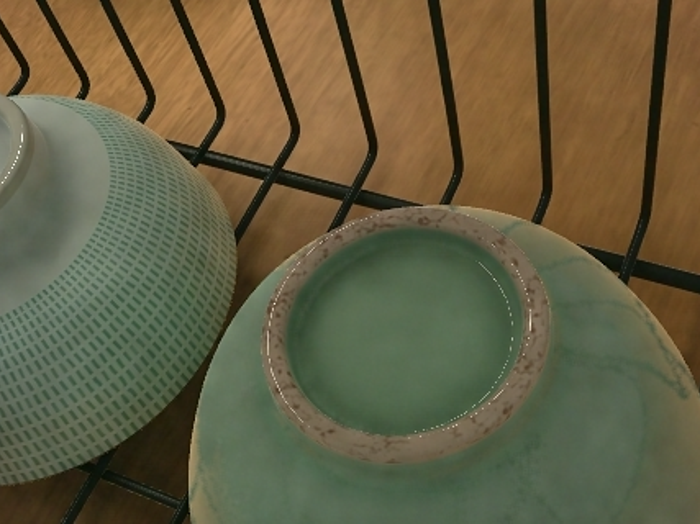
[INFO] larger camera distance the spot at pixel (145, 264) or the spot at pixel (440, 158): the spot at pixel (440, 158)
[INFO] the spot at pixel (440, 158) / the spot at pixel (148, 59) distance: 0.124 meters
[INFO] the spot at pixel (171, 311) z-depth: 0.242 meters
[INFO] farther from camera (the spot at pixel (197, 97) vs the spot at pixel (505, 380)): the spot at pixel (197, 97)
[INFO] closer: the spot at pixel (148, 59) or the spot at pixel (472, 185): the spot at pixel (472, 185)
